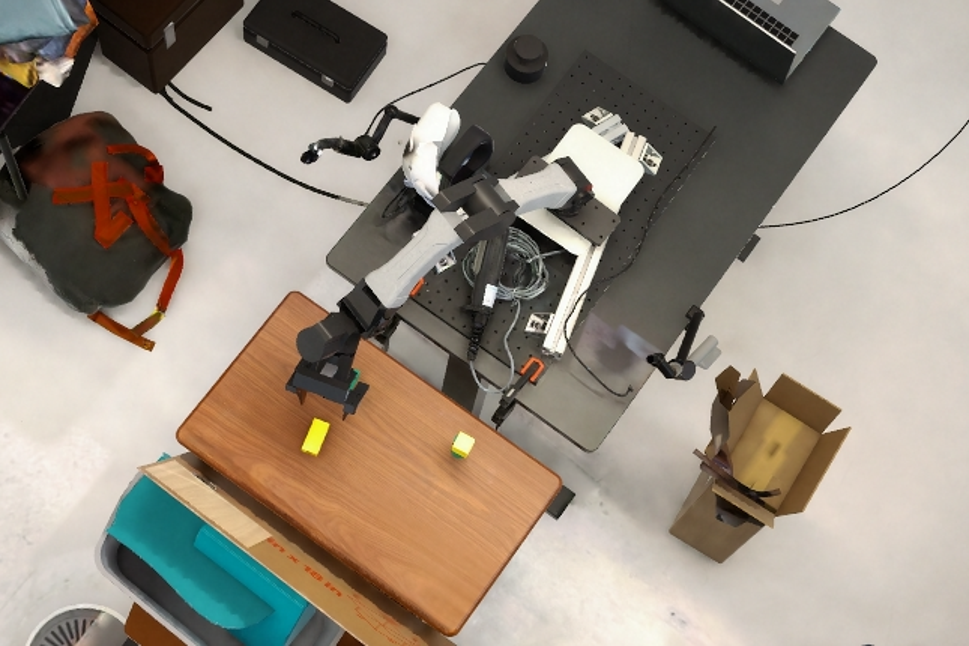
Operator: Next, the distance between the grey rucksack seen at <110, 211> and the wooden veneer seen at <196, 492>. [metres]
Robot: 1.07 metres
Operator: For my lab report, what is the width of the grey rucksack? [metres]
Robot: 0.47 metres
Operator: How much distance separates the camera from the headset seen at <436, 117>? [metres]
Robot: 3.10 metres
